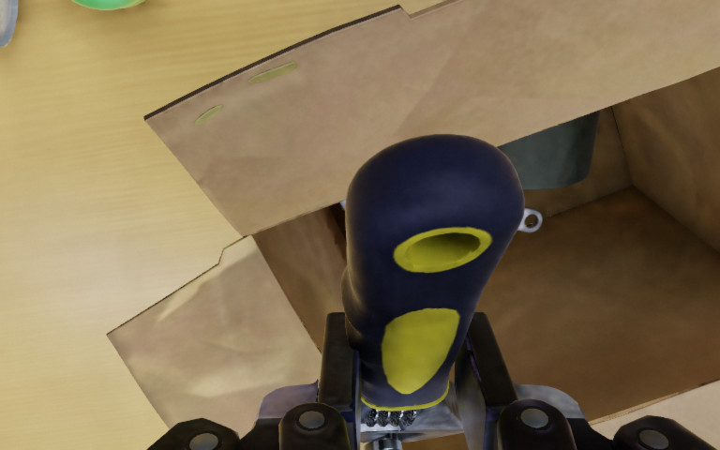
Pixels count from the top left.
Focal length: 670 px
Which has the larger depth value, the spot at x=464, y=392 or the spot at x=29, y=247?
The spot at x=29, y=247.
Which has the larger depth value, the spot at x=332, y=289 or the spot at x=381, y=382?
The spot at x=332, y=289.
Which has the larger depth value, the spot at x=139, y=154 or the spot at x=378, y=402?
The spot at x=139, y=154.
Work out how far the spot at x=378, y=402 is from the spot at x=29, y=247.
46.0 centimetres.
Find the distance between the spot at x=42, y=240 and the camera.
54.0 centimetres.
